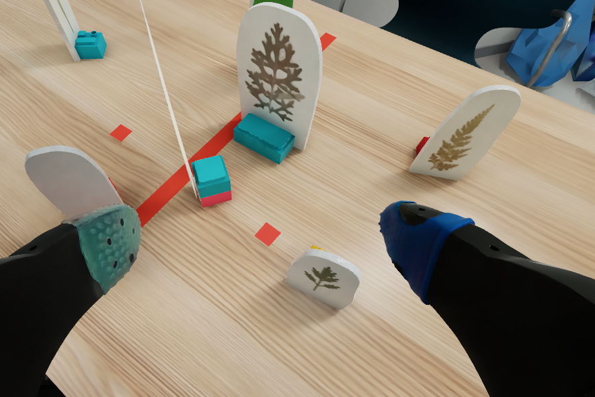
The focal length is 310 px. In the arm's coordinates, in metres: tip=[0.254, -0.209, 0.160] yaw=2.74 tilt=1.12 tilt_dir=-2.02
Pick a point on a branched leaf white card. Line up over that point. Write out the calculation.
Branched leaf white card: at (275, 96)
Going straight down, the gripper lands at: (251, 298)
Offset right in the image ≈ 0.019 m
Offset up in the image ≈ 0.191 m
Image right, in the arm's axes = (cos(yaw), sin(yaw)) = (cos(2.74), sin(2.74)) = (-0.920, 0.391)
Image up, in the arm's axes = (-sin(yaw), cos(yaw)) = (-0.391, -0.920)
Move = offset right × image right + offset up × image up = 0.019 × (-0.920, 0.391) + 0.191 × (-0.391, -0.920) = (-0.092, -0.168) m
New position = tip + move = (0.254, -0.209) + (-0.092, -0.168) = (0.162, -0.377) m
Distance to move = √((-0.092)² + (-0.168)²) = 0.192 m
Lined up before moving (within 0.02 m)? 0.192 ≥ 0.02, so no
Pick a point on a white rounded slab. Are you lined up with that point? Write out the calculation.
White rounded slab: at (80, 173)
Going straight down, the gripper lands at: (251, 298)
Offset right in the image ≈ -0.142 m
Offset up in the image ≈ 0.080 m
Image right, in the arm's axes = (cos(yaw), sin(yaw)) = (cos(2.74), sin(2.74)) = (-0.920, 0.391)
Image up, in the arm's axes = (-sin(yaw), cos(yaw)) = (-0.391, -0.920)
Move = offset right × image right + offset up × image up = -0.142 × (-0.920, 0.391) + 0.080 × (-0.391, -0.920) = (0.099, -0.129) m
New position = tip + move = (0.254, -0.209) + (0.099, -0.129) = (0.353, -0.338) m
Distance to move = √(0.099² + (-0.129)²) = 0.163 m
Lined up (within 0.02 m)? 0.163 ≥ 0.02, so no
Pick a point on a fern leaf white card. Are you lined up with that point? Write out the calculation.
Fern leaf white card: at (476, 113)
Going straight down, the gripper lands at: (251, 298)
Offset right in the image ≈ 0.196 m
Offset up in the image ≈ 0.148 m
Image right, in the arm's axes = (cos(yaw), sin(yaw)) = (cos(2.74), sin(2.74)) = (-0.920, 0.391)
Image up, in the arm's axes = (-sin(yaw), cos(yaw)) = (-0.391, -0.920)
Move = offset right × image right + offset up × image up = 0.196 × (-0.920, 0.391) + 0.148 × (-0.391, -0.920) = (-0.238, -0.060) m
New position = tip + move = (0.254, -0.209) + (-0.238, -0.060) = (0.016, -0.269) m
Distance to move = √((-0.238)² + (-0.060)²) = 0.245 m
Lined up (within 0.02 m)? 0.245 ≥ 0.02, so no
